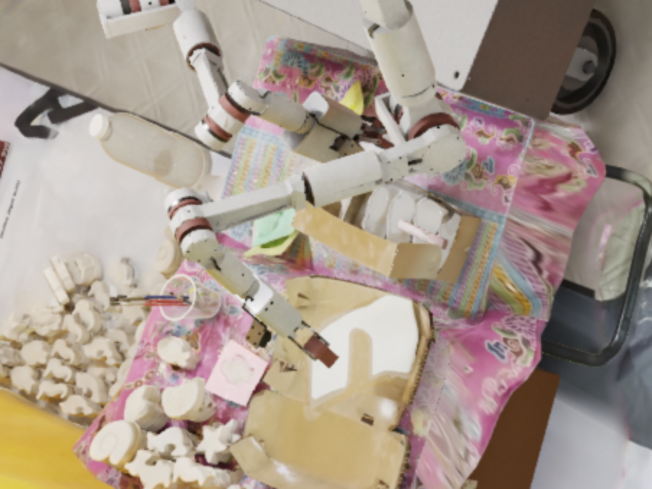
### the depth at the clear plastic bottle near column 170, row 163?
About 3.98 meters

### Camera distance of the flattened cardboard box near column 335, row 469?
About 3.26 meters

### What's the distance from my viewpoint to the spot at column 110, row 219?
About 4.19 meters

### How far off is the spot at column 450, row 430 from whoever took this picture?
About 3.22 meters

